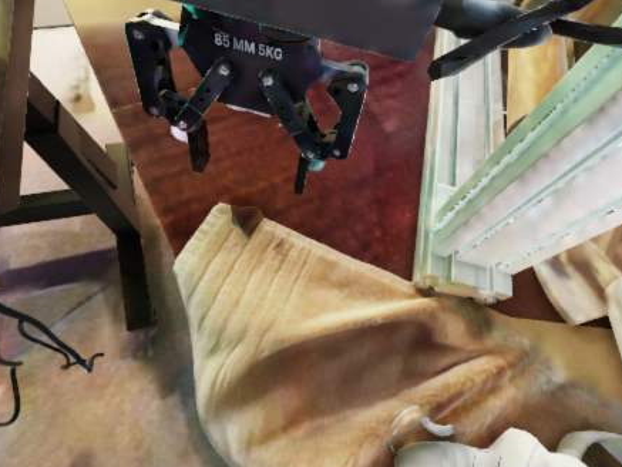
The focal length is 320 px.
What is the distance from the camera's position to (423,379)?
0.875 feet

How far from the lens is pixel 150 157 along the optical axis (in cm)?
35.2

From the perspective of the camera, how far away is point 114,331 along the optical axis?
38.83 inches

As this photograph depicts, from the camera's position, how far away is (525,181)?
183 millimetres

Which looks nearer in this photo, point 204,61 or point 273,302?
point 204,61

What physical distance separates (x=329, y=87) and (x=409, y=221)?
20.2cm

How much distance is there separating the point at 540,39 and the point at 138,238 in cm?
103.3

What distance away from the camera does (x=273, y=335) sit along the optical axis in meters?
0.268

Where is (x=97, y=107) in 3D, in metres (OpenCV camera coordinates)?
(-0.836, -0.498, 1.314)

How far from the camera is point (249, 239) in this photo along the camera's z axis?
0.319 metres

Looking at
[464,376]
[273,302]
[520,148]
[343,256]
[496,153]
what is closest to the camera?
[520,148]

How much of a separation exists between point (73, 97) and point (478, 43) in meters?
1.648

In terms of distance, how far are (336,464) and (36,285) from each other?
115.4 cm

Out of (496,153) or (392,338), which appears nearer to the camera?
(496,153)

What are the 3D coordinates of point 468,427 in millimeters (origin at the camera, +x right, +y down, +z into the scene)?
(126, 153, 253)

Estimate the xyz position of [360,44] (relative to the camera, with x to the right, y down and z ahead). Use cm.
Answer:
(1.5, -5.7, 9.6)

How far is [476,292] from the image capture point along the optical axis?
0.964 feet

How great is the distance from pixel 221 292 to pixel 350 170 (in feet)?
0.637

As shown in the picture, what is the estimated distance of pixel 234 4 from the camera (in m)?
0.092

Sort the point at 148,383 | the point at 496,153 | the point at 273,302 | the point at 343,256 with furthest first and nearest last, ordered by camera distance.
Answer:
the point at 148,383, the point at 343,256, the point at 273,302, the point at 496,153

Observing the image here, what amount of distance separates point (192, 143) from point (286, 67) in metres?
0.094

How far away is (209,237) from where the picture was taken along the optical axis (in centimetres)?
31.7
